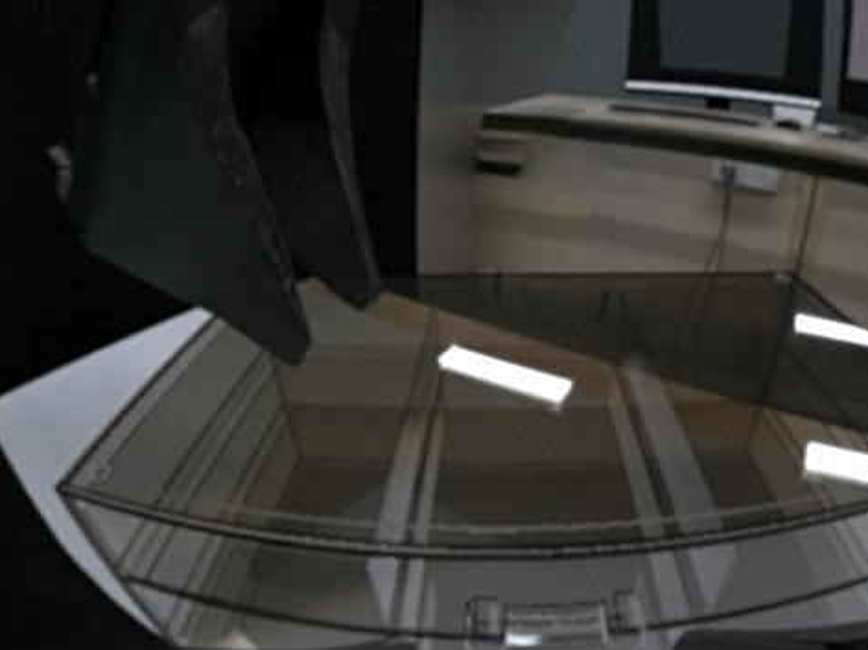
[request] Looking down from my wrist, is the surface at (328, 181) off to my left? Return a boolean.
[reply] true
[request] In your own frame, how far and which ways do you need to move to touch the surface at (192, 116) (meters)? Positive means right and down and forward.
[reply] (-0.079, -0.109, +0.022)
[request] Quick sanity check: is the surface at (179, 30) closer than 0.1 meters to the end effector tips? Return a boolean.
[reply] false
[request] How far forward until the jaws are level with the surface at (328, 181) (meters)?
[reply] 0.074
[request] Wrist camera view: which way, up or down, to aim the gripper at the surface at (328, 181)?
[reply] up
